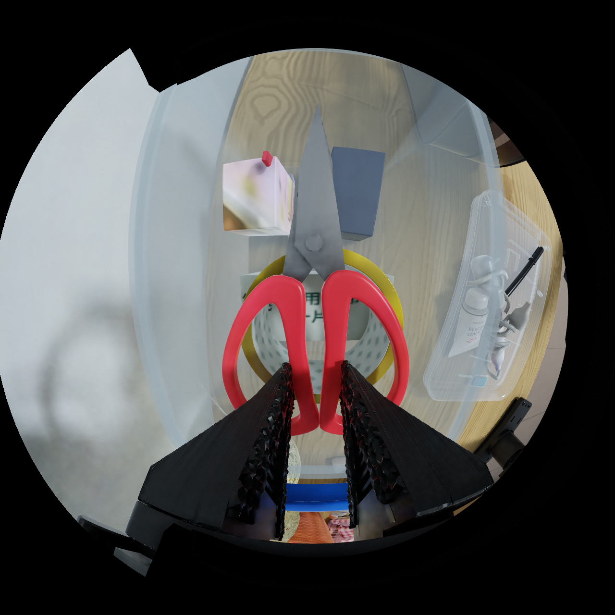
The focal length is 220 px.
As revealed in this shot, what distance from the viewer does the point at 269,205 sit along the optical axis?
0.135 metres

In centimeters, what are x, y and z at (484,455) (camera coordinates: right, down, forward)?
(35.8, 30.0, 26.1)

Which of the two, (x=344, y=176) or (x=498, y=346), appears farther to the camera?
(x=498, y=346)

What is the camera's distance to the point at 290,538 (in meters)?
0.211

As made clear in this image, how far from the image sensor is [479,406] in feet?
0.831

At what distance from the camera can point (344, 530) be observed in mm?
284

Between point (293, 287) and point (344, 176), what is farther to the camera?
point (344, 176)

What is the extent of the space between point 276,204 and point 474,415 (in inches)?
16.26

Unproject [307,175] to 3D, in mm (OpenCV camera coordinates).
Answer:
(0, -55, 79)

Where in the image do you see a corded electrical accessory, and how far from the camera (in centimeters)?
[515, 319], 16.5 centimeters

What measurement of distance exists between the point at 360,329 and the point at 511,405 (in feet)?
1.335

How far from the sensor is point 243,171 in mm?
127

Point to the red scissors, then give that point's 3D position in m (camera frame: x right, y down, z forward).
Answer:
(305, 252), at (-0.001, -0.022, 0.086)

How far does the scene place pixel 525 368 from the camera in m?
0.241

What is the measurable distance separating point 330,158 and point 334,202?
2.2cm

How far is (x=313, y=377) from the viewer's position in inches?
5.38

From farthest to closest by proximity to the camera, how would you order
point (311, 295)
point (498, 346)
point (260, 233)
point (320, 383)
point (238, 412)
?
point (498, 346)
point (260, 233)
point (311, 295)
point (320, 383)
point (238, 412)

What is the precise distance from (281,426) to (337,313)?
4.9 centimetres

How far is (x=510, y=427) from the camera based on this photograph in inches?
9.76
